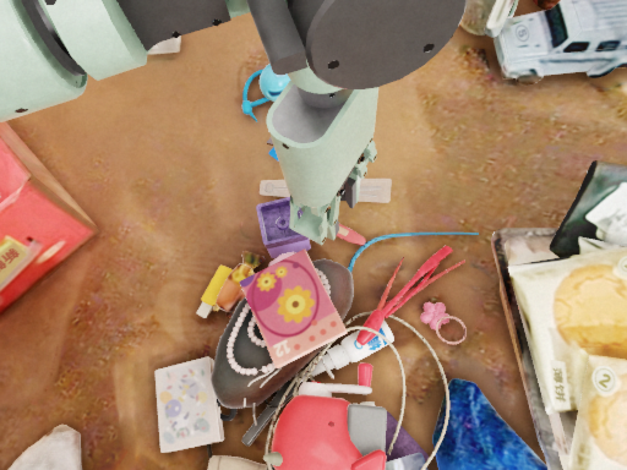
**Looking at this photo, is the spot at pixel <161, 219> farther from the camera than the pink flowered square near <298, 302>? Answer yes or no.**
Yes.

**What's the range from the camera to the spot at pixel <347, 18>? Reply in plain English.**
About 157 mm from the camera.

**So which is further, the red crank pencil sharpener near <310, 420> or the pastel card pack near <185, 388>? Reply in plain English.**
The pastel card pack, it's more distant.

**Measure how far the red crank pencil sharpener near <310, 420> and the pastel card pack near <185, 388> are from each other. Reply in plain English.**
Looks like 140 mm.

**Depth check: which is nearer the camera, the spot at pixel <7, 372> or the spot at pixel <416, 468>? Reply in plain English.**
It's the spot at pixel <416, 468>.

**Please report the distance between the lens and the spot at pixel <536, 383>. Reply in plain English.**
397 mm from the camera.

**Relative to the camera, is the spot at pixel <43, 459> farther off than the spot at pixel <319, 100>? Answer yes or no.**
Yes.

